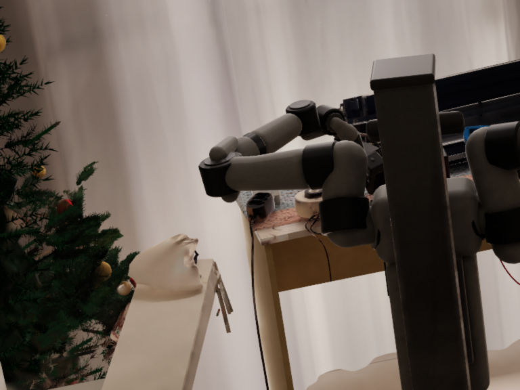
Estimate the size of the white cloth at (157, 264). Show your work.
True size ≈ 14.4 cm
Opposite edges: (129, 268), (194, 261)
Apparent size = √((194 - 129)² + (268 - 261)²) = 65 px
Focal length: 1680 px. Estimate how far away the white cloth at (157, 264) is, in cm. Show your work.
Depth = focal length × true size / apparent size = 1680 × 14.4 / 65 = 372.2 cm
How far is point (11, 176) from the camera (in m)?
3.74
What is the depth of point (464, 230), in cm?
309.7
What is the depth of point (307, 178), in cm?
315.6
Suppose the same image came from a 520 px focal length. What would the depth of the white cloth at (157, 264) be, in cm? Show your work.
Depth = focal length × true size / apparent size = 520 × 14.4 / 65 = 115.2 cm
